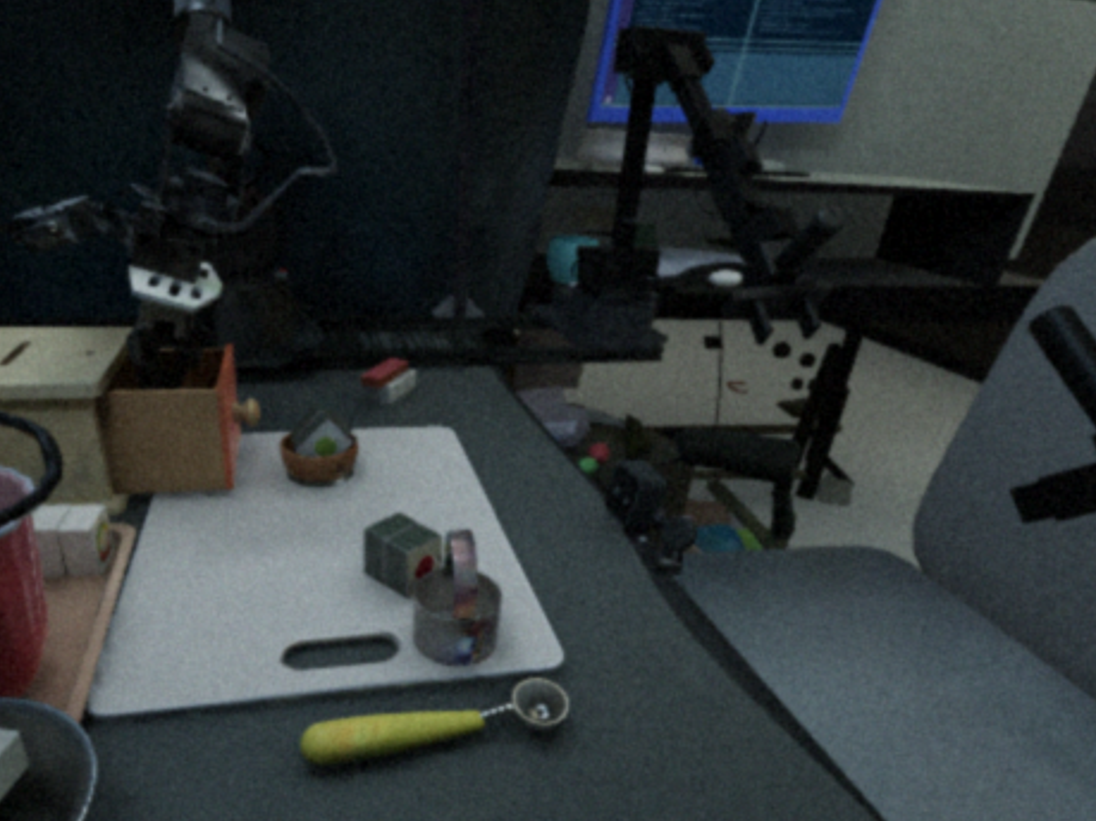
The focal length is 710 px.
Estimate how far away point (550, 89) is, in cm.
108.4
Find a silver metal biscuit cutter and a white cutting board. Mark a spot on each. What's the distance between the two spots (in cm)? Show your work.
Silver metal biscuit cutter: at (471, 631), depth ≈ 41.1 cm
White cutting board: at (170, 655), depth ≈ 41.9 cm
Difference across the image ≈ 17.9 cm
Depth difference = 41.9 - 41.1 = 0.8 cm
Straight-line distance = √(difference across the image² + depth difference²) = √(17.9² + 0.8²) = 17.9 cm
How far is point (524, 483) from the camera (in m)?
0.65
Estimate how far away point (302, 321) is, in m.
0.96
